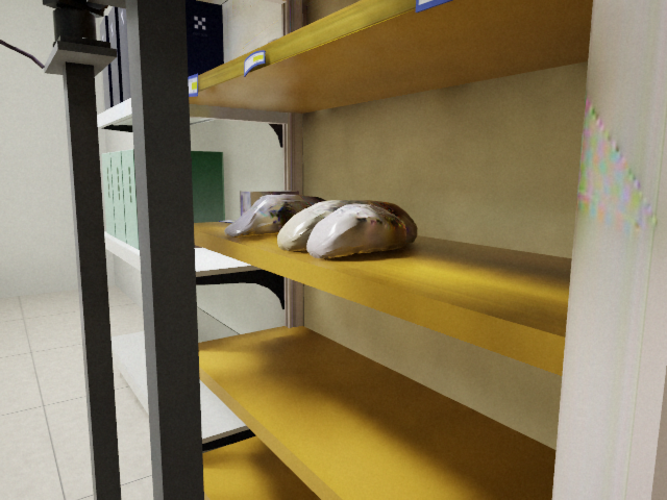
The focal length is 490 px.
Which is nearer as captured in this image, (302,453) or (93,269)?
(302,453)

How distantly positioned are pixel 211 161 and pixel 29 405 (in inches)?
41.00

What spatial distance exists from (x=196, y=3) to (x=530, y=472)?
140.7 cm

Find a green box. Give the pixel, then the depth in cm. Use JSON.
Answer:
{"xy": [118, 188], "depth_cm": 156.4}

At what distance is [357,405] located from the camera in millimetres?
823

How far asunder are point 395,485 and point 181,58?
54.2 centimetres

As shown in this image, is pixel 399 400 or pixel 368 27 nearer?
pixel 368 27

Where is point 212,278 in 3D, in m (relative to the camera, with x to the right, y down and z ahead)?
(-0.282, 0.067, 1.139)

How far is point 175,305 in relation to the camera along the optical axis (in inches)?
18.73

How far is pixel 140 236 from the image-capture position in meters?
0.48

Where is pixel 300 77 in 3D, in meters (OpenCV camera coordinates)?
(-0.049, -0.256, 0.729)

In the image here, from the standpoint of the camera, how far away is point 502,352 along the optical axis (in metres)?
0.38

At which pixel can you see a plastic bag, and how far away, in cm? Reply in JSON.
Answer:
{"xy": [364, 238], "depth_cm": 64.2}

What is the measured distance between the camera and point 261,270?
1.21 meters

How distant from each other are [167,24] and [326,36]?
173mm

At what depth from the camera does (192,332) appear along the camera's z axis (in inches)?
19.25

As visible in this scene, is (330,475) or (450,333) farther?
(330,475)

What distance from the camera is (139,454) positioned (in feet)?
4.51

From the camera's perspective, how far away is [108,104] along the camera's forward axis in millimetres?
1602
